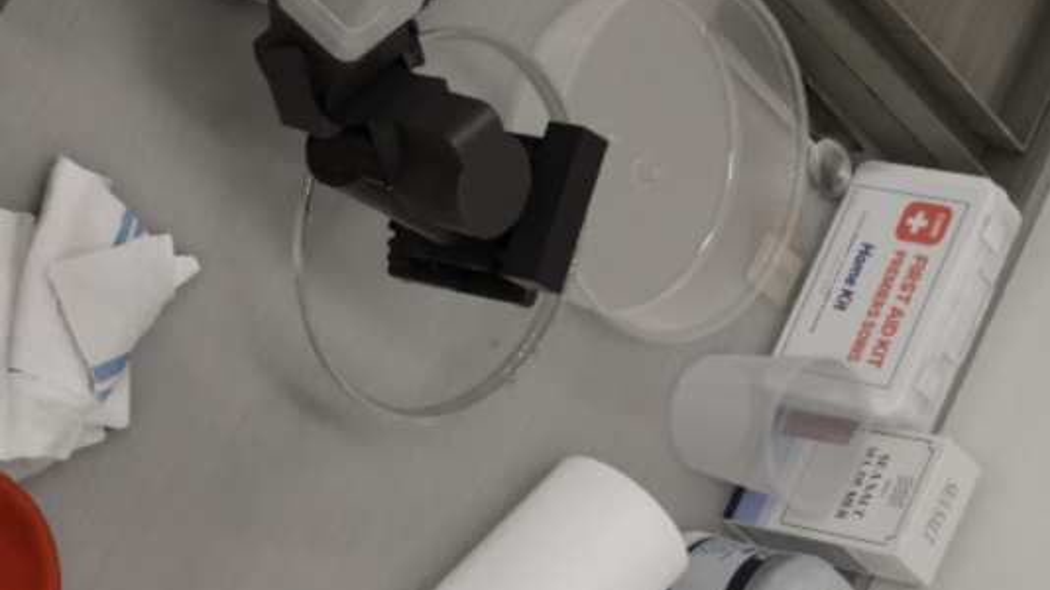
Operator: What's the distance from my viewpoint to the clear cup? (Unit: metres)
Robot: Somewhere near 2.22 metres.
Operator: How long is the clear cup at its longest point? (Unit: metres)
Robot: close to 0.15 metres
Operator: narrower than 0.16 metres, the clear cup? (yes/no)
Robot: Yes
